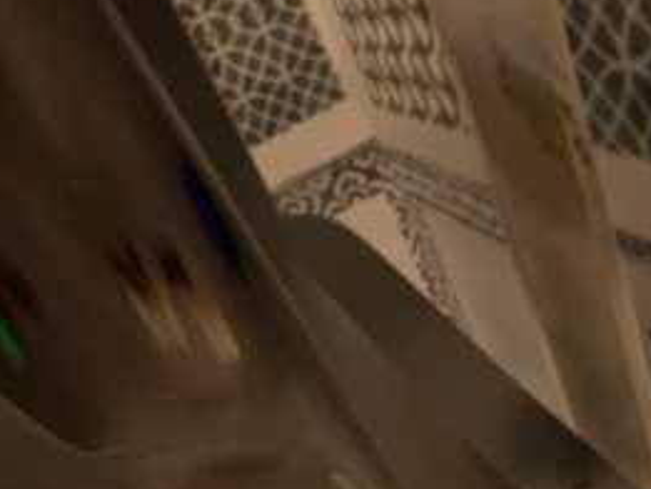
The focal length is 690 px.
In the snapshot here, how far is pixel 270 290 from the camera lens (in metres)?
0.086

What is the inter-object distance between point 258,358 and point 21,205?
0.124 ft

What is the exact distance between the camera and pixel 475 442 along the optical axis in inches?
5.15

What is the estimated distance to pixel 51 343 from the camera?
0.324ft

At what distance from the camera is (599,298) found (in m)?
0.120

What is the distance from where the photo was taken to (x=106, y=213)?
9.4 cm

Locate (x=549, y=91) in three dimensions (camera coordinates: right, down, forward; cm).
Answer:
(3.4, -2.3, 10.6)

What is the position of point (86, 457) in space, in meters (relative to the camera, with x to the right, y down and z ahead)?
(-0.032, 0.029, 0.092)

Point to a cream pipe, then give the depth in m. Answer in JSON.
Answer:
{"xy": [574, 278], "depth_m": 0.118}

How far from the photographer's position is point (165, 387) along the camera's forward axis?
0.324ft

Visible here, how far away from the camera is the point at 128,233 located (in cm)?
9.4

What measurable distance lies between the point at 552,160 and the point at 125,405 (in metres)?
0.075

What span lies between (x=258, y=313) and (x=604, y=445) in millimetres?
87

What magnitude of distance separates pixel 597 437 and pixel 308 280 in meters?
0.115

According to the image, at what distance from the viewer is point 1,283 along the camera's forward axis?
9.7 cm
